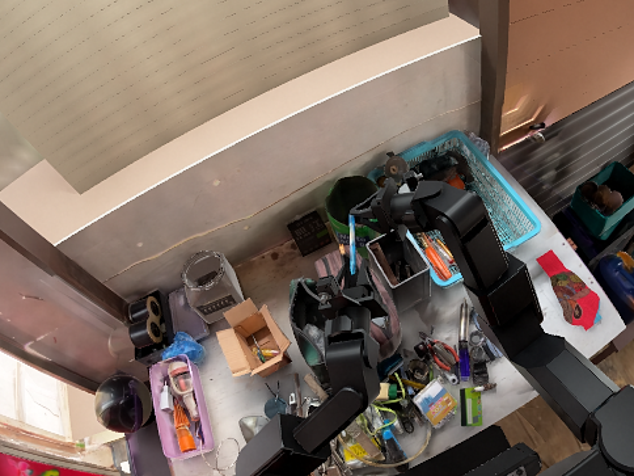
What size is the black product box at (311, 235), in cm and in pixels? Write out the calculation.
True size: about 10.0 cm
Edge pixels: (302, 217), (318, 249)
Size in the image = sqrt((318 - 302)^2 + (249 - 217)^2) = 36 px
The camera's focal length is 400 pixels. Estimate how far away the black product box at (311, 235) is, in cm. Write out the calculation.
Depth = focal length * true size / size in the image = 400 * 10.0 / 36 = 111.1 cm
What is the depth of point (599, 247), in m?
1.22
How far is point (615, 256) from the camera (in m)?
1.21
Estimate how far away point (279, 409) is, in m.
0.93
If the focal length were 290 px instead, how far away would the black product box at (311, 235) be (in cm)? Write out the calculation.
Depth = focal length * true size / size in the image = 290 * 10.0 / 36 = 80.6 cm
